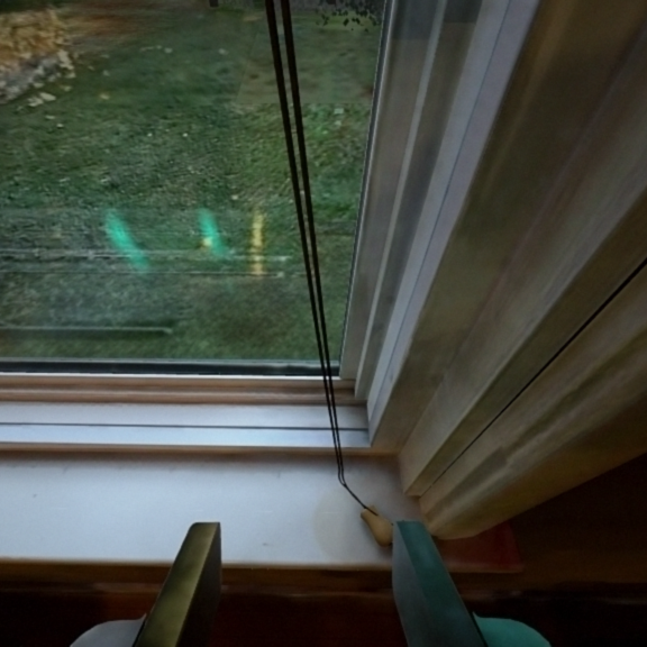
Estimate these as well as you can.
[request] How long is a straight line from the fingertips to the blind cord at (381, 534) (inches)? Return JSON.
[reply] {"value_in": 9.3}
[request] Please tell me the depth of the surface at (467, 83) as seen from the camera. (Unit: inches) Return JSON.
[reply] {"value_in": 5.5}
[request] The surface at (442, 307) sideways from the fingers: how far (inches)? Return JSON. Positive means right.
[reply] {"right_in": 2.8}
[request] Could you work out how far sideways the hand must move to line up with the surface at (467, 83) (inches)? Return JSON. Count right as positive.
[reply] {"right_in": 2.4}
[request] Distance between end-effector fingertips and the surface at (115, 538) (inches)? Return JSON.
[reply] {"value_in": 11.5}
